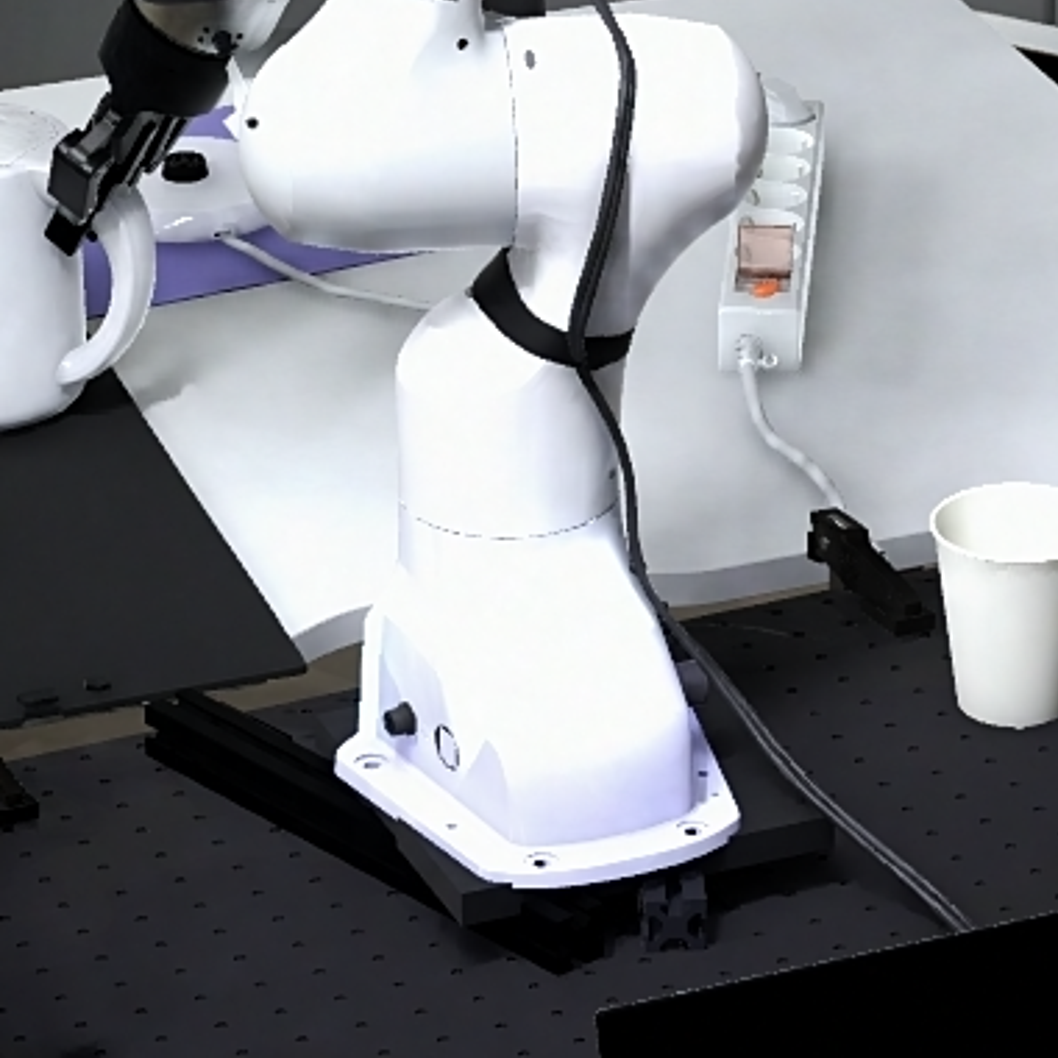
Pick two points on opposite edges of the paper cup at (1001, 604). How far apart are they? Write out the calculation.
Real size ~ 12.7 cm
Edges: (979, 720), (1024, 484)
Apparent size = sqrt((1024 - 979)**2 + (720 - 484)**2) = 240 px
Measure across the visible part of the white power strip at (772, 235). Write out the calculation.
Real size ~ 5.0 cm
Edges: (730, 231), (812, 240)
Apparent size = sqrt((812 - 730)**2 + (240 - 231)**2) = 82 px
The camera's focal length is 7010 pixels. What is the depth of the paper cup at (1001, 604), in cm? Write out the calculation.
Distance from the camera = focal length * real size / apparent size = 7010 * 12.7 / 240 = 370.9 cm
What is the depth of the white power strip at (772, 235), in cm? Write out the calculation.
Distance from the camera = focal length * real size / apparent size = 7010 * 5.0 / 82 = 427.4 cm
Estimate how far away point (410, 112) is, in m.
3.35
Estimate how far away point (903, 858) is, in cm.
351.6
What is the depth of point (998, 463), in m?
4.01
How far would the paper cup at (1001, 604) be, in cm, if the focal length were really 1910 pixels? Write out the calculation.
Distance from the camera = focal length * real size / apparent size = 1910 * 12.7 / 240 = 101.1 cm
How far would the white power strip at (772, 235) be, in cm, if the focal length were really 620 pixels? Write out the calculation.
Distance from the camera = focal length * real size / apparent size = 620 * 5.0 / 82 = 37.8 cm
